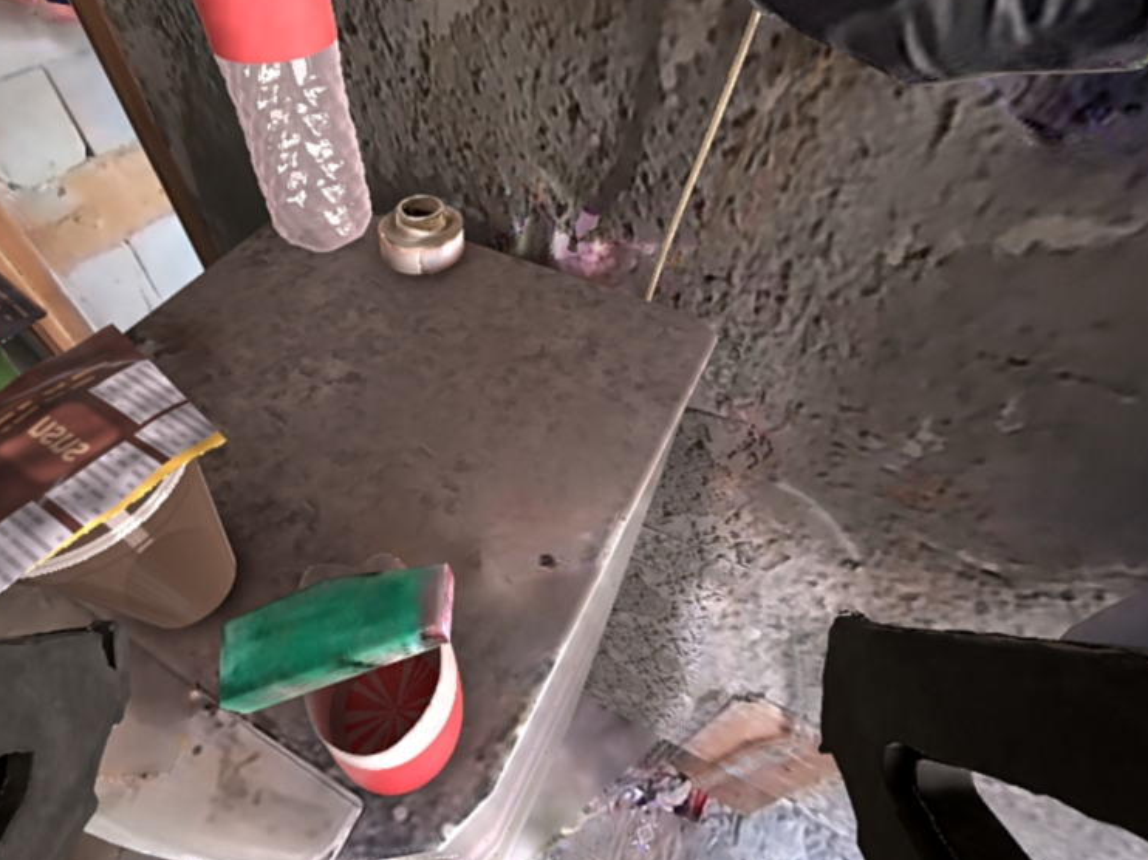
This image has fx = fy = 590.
### Planning a pinch grasp: is the green packet at (339, 631) narrower than the 1.3 centimeters finger gap?
no

### Compare the depth of the green packet at (339, 631) and the brown coffee sachet at (87, 413); which is closer to the camera?
the green packet

### what is distance of the tall clear bottle at (297, 150) to the camera
(Unit: cm) Round it.
33 centimeters

